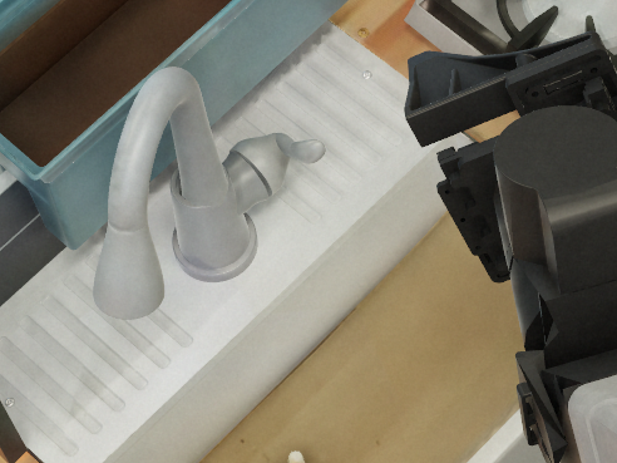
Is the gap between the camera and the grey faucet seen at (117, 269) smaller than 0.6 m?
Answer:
No
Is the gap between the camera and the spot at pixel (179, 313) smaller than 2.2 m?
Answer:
Yes
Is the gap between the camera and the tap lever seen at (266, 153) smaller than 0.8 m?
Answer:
No
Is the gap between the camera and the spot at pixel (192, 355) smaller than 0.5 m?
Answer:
No
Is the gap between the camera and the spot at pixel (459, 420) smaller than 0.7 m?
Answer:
No
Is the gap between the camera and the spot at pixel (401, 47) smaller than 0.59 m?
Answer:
No
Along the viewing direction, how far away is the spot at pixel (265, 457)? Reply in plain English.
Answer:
The spot at pixel (265, 457) is at a depth of 1.31 m.
